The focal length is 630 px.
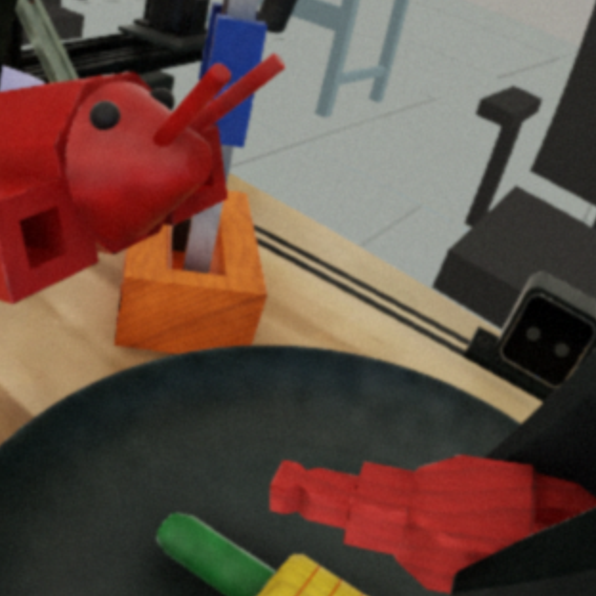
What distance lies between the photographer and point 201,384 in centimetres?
24.2

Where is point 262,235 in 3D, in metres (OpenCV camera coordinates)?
(-0.022, -0.038, 0.390)

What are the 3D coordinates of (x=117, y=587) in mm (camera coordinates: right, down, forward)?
(-52, 94, 182)

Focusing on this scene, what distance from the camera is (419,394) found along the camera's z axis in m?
0.266

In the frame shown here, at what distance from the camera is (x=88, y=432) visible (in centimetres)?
20.9

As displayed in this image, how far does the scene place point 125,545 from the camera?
0.195m

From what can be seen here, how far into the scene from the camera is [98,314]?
11.45 inches

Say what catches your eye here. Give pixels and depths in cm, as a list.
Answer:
- lobster (50, 180): 8.9 cm

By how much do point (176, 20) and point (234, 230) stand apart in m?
0.420

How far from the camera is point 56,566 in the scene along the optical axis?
0.179 meters

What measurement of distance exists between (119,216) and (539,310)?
0.878 ft

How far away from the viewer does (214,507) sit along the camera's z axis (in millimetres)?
219

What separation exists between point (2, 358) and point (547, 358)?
26.9 centimetres

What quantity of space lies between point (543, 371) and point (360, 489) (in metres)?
0.254

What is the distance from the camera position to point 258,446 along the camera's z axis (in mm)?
247
